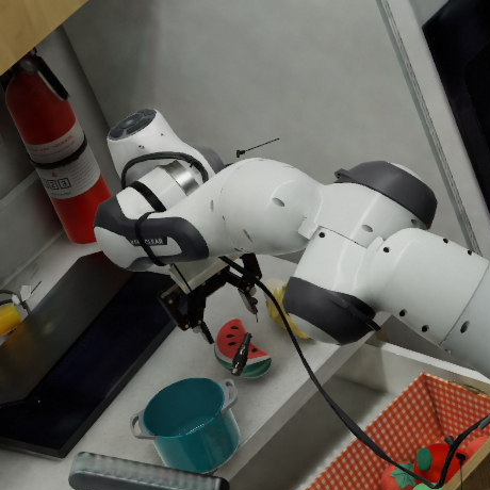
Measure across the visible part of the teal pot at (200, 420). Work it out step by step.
Physical size ≈ 14.1 cm
Edge pixels: (129, 426), (238, 426)
Size in pixels = 238 - 129 = 109 px
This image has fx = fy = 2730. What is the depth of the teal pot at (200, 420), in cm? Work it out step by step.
Depth = focal length * physical size / size in pixels = 2730 * 14.1 / 109 = 353.1 cm
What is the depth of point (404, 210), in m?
3.049
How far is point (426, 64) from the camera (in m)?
3.471
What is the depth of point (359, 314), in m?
3.018
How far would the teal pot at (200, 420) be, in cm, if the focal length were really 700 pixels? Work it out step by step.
Depth = focal length * physical size / size in pixels = 700 * 14.1 / 109 = 90.6 cm
